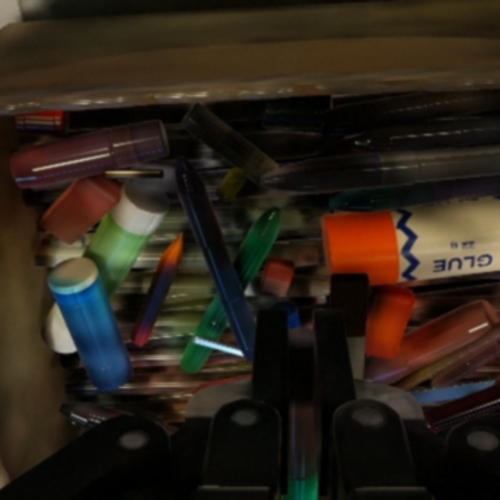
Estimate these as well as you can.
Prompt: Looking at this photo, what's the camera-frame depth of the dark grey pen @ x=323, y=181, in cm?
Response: Looks like 21.5 cm.

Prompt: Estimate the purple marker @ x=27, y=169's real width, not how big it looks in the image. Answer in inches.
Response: Close to 0.5 in.

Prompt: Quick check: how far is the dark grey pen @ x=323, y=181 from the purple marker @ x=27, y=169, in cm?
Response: Roughly 8.8 cm in a straight line.

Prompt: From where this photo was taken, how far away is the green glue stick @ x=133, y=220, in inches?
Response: Its depth is about 9.4 in.

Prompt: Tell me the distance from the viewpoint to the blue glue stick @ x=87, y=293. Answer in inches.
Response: 9.5 in.

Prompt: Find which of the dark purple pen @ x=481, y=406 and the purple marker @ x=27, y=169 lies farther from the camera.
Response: The dark purple pen, I'd say.

